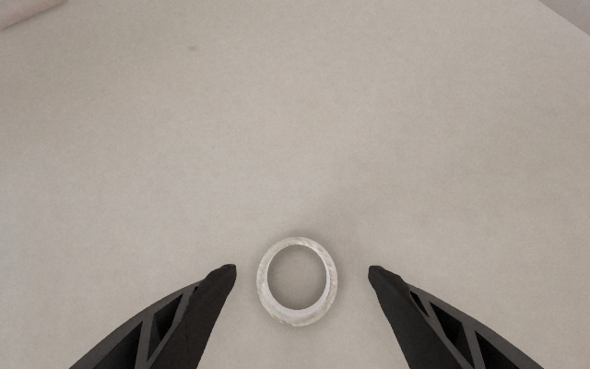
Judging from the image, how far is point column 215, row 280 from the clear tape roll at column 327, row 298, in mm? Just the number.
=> 61
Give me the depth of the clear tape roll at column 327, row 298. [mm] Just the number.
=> 105
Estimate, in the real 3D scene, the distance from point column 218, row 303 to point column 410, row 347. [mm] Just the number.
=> 75
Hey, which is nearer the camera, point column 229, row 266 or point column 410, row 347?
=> point column 410, row 347
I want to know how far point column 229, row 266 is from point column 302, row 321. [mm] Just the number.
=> 49
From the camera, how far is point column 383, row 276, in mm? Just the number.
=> 87
